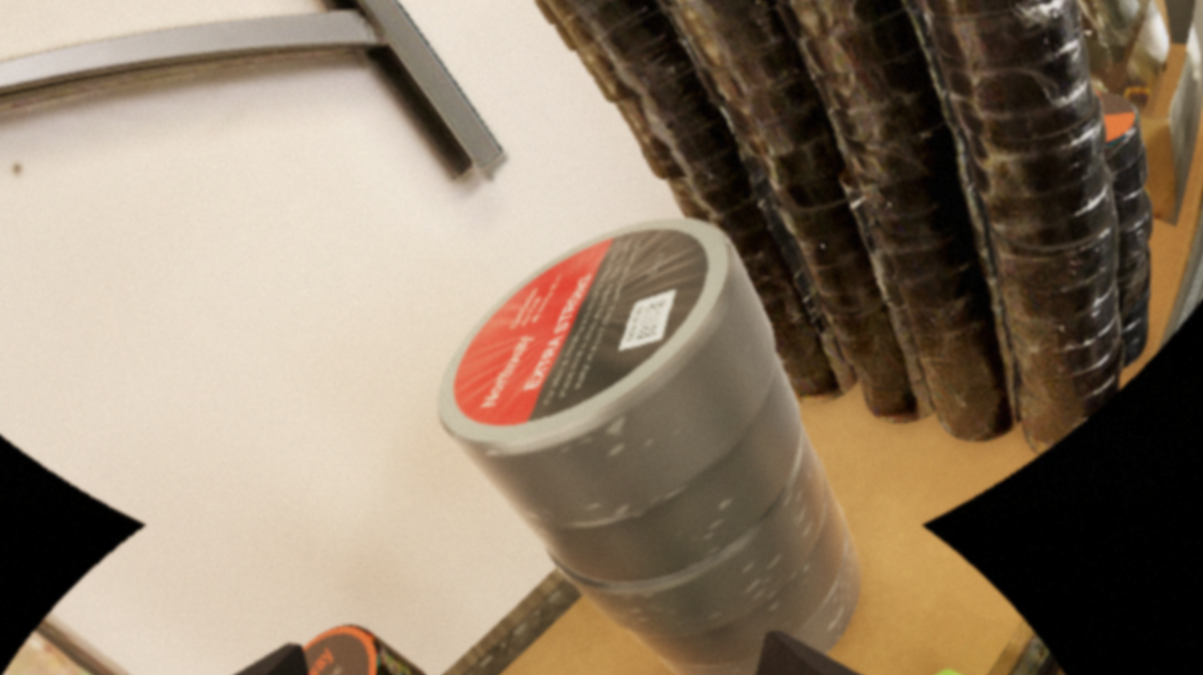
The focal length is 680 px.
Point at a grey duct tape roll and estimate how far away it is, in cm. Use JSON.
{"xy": [595, 325], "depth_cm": 27.8}
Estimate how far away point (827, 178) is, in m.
0.34
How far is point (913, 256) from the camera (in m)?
0.32
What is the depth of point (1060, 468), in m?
0.01
